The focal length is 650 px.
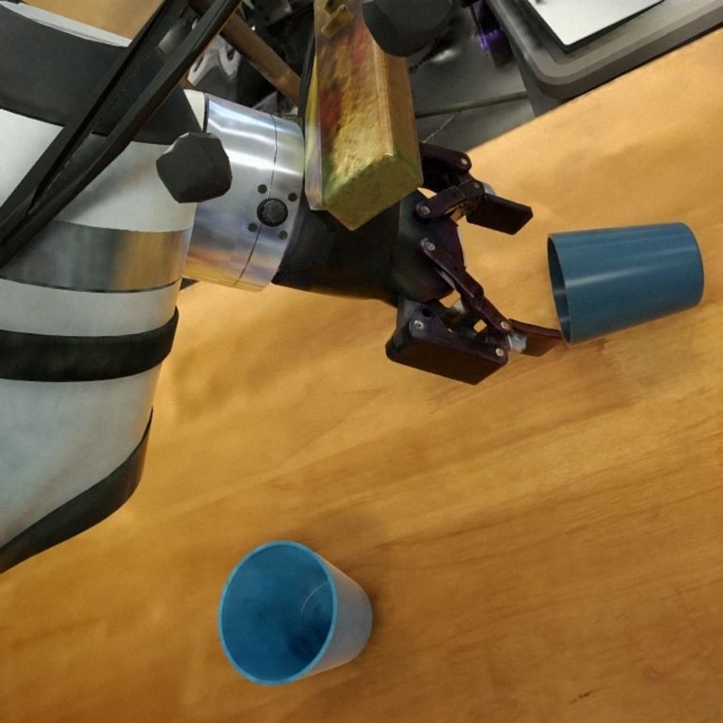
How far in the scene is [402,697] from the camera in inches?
15.99

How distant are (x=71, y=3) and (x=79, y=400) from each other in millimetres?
938

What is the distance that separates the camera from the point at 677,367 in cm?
42.3

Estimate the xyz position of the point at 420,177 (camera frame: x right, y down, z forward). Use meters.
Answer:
(0.022, -0.069, 0.242)

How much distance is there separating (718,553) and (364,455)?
0.772 feet

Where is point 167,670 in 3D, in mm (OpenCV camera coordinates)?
(-143, 227, 475)

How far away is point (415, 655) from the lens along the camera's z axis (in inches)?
16.27

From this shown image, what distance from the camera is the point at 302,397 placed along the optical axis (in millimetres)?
527

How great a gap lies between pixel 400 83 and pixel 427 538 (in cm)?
29.5

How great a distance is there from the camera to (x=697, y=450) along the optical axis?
39.8 cm

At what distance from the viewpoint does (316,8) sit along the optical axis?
305 millimetres

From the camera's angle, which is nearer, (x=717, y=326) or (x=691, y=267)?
(x=691, y=267)

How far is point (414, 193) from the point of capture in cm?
37.2

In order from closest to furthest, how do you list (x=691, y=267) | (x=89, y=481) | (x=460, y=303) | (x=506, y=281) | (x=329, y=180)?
(x=89, y=481) → (x=329, y=180) → (x=460, y=303) → (x=691, y=267) → (x=506, y=281)

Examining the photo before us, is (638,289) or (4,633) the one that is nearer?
(638,289)

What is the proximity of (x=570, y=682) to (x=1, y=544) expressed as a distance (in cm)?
31.8

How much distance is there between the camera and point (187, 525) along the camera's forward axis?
0.52 meters
